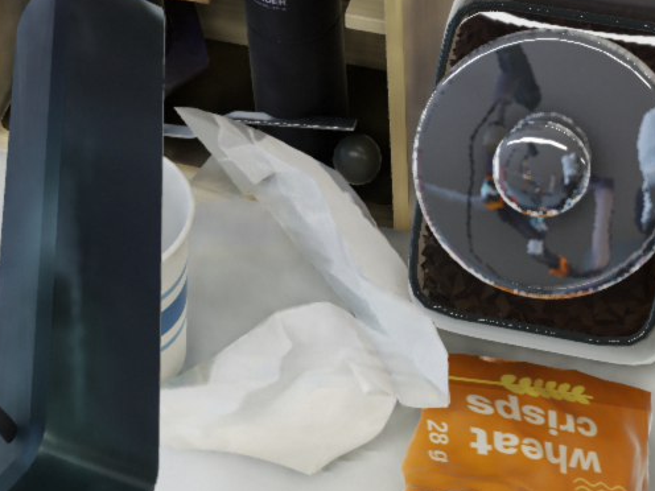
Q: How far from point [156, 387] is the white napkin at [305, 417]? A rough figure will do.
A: My estimate is 0.60 meters.
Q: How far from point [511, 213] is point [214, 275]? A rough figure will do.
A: My estimate is 0.22 meters.
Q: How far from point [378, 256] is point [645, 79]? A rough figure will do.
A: My estimate is 0.18 meters.
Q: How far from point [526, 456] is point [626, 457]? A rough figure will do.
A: My estimate is 0.05 meters.
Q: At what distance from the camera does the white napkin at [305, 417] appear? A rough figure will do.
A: I'd say 1.16 meters.
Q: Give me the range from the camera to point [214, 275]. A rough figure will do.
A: It's roughly 1.27 meters from the lens.
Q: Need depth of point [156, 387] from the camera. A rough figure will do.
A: 0.56 meters or so.
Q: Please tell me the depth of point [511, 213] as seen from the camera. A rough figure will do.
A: Somewhere near 1.10 meters.
